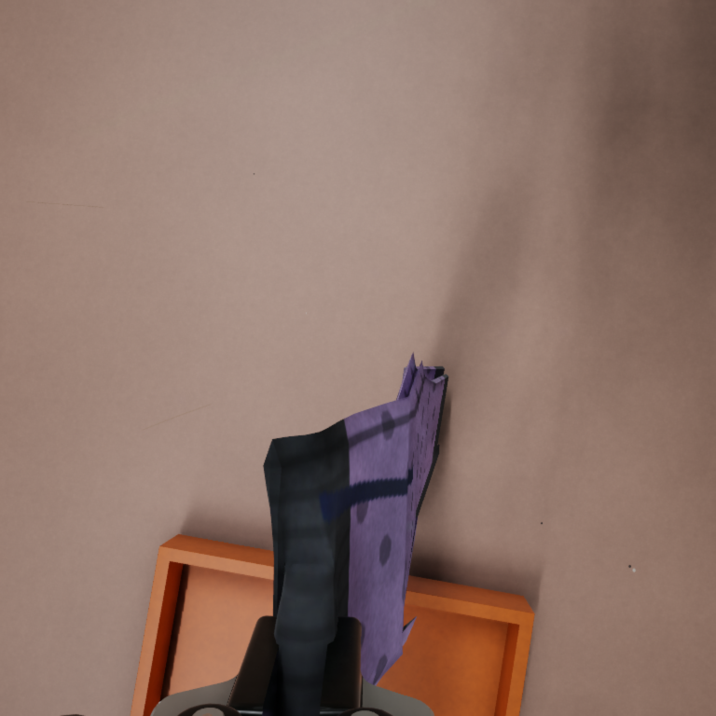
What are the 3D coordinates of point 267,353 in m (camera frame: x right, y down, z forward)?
(-0.062, -0.003, 0.498)

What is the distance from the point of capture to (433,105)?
0.50 m

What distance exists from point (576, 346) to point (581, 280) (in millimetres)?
44

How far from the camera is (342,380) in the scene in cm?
49.4

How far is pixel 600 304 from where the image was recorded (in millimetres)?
487

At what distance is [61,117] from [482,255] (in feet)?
1.01

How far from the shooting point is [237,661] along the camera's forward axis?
0.48 meters

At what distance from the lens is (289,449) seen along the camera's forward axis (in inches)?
6.11

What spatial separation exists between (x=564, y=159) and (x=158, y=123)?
27.9 centimetres

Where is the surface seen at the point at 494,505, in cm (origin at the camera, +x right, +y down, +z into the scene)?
(9.0, 9.7, 48.5)

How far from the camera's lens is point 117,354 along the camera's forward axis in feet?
1.65

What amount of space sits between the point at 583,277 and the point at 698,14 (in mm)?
193

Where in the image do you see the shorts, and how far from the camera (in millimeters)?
[372,465], 198 millimeters

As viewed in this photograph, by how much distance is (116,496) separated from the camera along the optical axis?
49.9 cm

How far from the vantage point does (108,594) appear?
49.6 centimetres

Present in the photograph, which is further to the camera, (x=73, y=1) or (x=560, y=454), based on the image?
(x=73, y=1)
